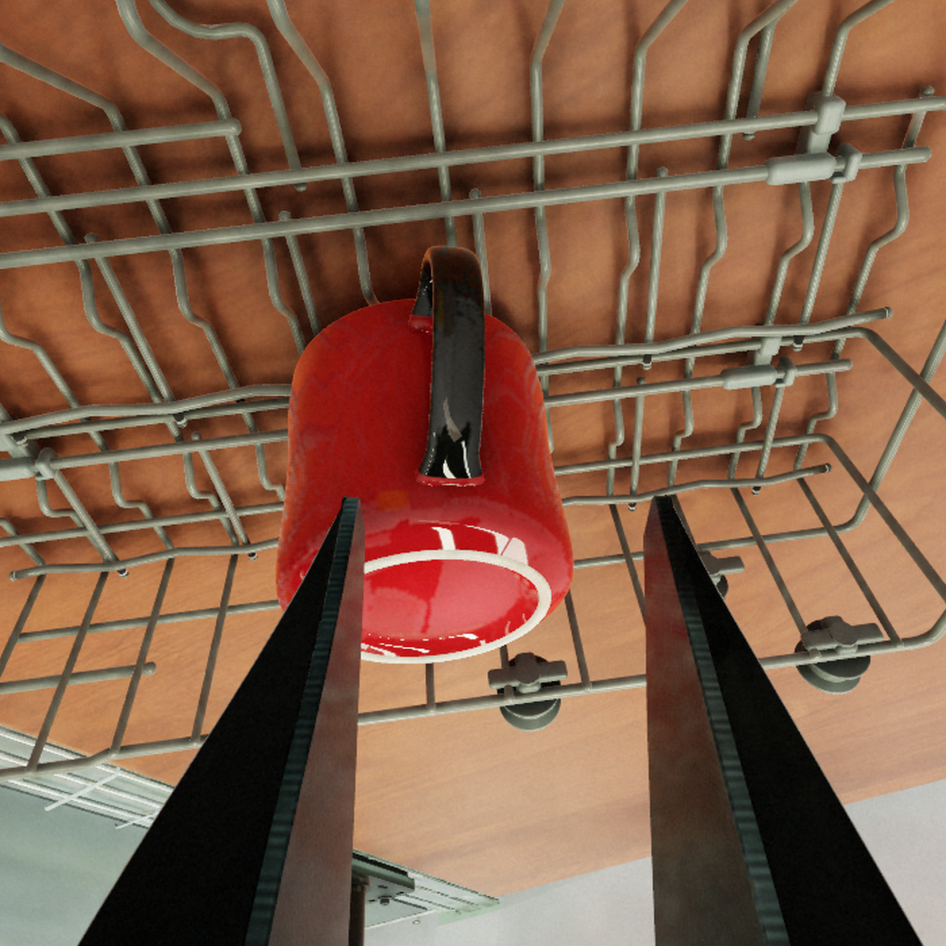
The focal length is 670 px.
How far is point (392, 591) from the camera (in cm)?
18.5
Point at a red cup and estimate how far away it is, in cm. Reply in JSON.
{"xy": [480, 508], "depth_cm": 16.6}
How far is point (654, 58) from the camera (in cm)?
19.2
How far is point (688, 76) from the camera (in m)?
0.196
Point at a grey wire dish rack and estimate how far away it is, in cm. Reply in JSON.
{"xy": [820, 661], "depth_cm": 25.3}
